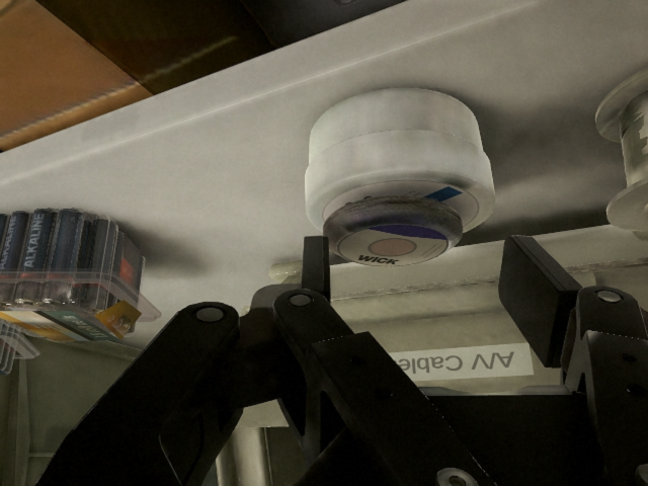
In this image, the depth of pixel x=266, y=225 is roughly 246 millimeters.
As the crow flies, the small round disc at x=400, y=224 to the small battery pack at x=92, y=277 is 133 millimeters.
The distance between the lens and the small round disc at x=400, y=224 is 148 millimeters.
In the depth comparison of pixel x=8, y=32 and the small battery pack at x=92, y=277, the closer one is the small battery pack at x=92, y=277.
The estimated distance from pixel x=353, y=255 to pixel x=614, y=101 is 90 millimeters.
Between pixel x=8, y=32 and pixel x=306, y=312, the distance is 278 millimeters.
